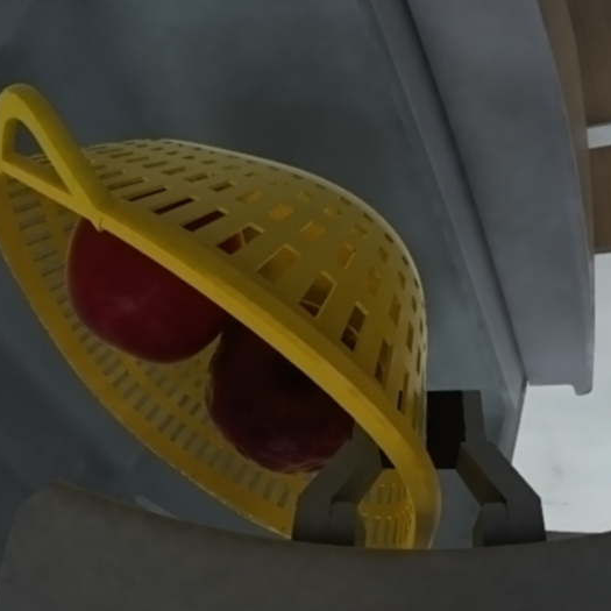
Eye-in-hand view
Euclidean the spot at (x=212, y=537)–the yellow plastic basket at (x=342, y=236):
7.3 cm.
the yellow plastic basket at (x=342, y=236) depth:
9.9 cm.
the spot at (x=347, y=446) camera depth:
10.6 cm.
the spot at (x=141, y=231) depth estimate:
6.8 cm.
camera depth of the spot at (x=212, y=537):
8.7 cm.
